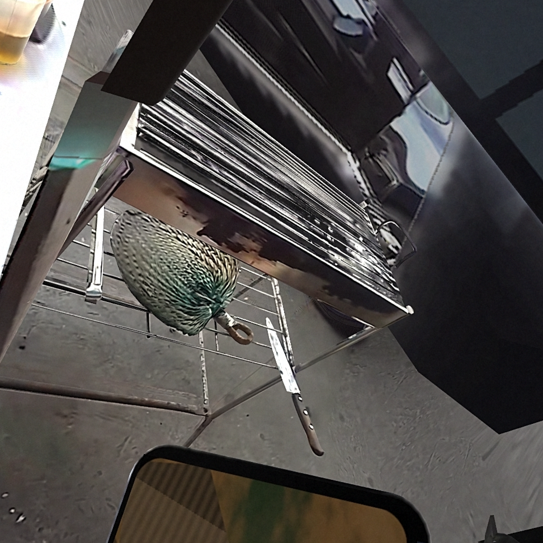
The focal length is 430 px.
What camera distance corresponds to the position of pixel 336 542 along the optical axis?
0.093m

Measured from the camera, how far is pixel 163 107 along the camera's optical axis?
562 millimetres

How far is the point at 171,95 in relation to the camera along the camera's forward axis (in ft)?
1.947

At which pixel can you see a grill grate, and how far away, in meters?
(258, 208), 0.534 meters

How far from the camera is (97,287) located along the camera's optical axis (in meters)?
0.650

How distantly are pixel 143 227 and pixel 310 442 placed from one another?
0.502m

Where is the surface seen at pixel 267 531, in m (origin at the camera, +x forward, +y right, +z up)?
(0.096, -0.001, -0.058)

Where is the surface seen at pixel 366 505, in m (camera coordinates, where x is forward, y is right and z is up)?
(0.095, 0.021, -0.052)

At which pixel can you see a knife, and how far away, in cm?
(279, 358), 88.0 cm

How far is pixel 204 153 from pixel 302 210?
0.707ft

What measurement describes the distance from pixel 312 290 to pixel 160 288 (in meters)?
0.275

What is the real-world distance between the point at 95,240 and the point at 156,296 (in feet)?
0.433

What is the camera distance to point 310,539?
9.4 centimetres

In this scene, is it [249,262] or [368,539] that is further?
[249,262]

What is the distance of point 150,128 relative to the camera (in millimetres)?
516

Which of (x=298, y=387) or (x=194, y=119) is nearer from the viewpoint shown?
(x=194, y=119)

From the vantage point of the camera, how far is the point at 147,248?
78.6 centimetres

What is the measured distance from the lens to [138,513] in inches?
3.99
